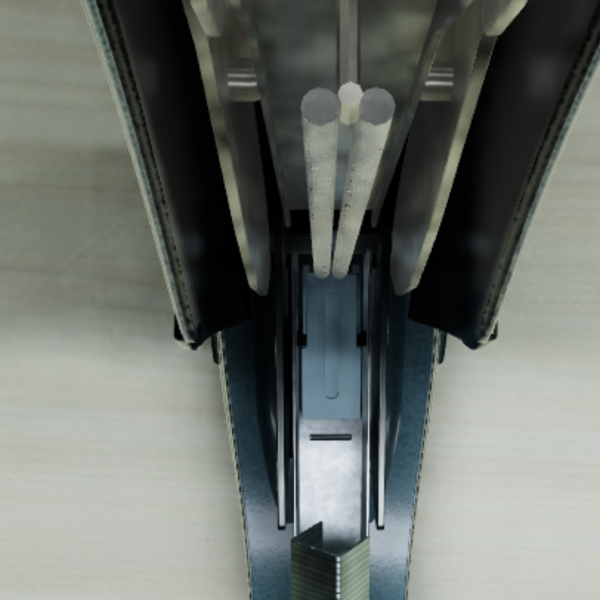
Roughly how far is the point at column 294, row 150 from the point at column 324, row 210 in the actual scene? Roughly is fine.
~2 centimetres
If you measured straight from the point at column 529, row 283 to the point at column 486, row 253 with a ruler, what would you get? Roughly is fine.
~10 centimetres
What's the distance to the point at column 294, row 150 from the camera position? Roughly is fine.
~12 centimetres
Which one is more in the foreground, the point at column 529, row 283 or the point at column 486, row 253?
The point at column 486, row 253
